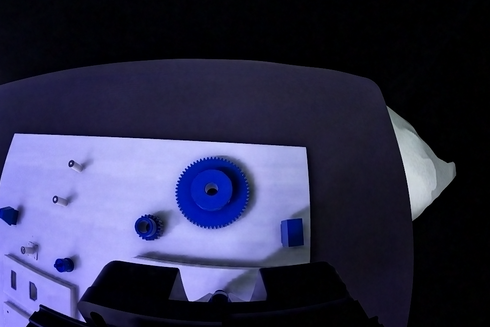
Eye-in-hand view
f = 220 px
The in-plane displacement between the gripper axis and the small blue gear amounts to 2.1 inches left and 1.2 inches up.
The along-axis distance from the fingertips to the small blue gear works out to 1.5 inches.
